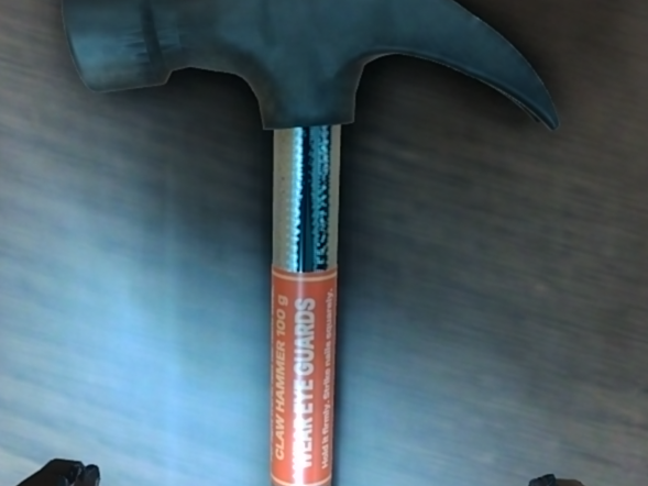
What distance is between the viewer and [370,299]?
0.144 metres

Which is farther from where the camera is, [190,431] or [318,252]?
[190,431]

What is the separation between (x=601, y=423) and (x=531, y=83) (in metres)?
0.060

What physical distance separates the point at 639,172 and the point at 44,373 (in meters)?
0.100

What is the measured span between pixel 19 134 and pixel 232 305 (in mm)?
42

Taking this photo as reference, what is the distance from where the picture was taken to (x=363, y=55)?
4.78 inches

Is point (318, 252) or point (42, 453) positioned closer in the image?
point (318, 252)

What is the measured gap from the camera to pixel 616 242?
14.0 centimetres

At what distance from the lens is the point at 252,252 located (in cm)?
14.3

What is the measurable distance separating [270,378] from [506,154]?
0.052 metres

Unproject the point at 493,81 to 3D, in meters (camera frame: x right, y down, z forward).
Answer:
(0.023, -0.022, 0.122)

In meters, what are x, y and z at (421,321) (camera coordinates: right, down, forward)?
(0.016, 0.013, 0.144)

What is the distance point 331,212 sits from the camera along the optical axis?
0.426 feet

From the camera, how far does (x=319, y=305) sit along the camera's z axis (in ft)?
0.433

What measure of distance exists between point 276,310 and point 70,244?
0.116 ft

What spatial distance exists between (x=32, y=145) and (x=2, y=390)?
4.1cm

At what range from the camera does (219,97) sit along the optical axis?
0.137 m

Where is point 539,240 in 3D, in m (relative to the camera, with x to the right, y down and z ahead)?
(0.034, 0.000, 0.141)

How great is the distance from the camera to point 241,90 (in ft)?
0.449

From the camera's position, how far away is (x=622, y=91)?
5.31 inches
